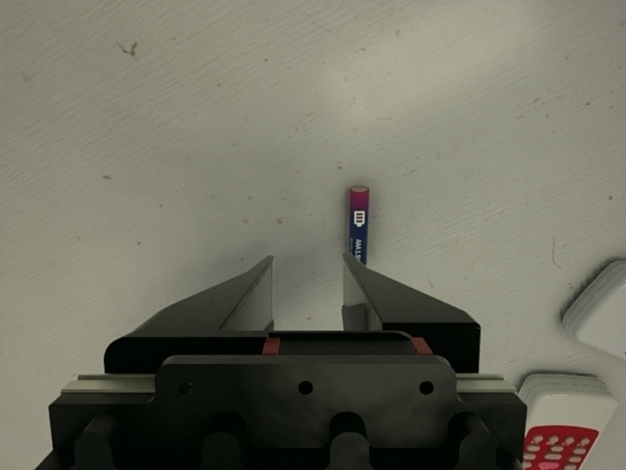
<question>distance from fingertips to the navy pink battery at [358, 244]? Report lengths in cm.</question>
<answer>5.5 centimeters from the fingertips.</answer>
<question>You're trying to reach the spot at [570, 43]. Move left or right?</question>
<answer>Right, I think.</answer>
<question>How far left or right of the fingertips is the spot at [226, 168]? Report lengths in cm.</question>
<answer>Close to 4.2 centimeters to the left.</answer>
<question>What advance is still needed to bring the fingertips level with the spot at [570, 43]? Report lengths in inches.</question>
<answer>1.1 inches in the pointing direction.</answer>
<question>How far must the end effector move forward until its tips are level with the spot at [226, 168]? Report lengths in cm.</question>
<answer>Still 4.8 centimeters.</answer>
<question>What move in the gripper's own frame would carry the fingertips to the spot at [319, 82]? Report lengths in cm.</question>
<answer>Move 0.4 centimeters to the right, 8.5 centimeters up and 3.5 centimeters forward.</answer>
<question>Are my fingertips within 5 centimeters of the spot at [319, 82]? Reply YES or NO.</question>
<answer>NO</answer>
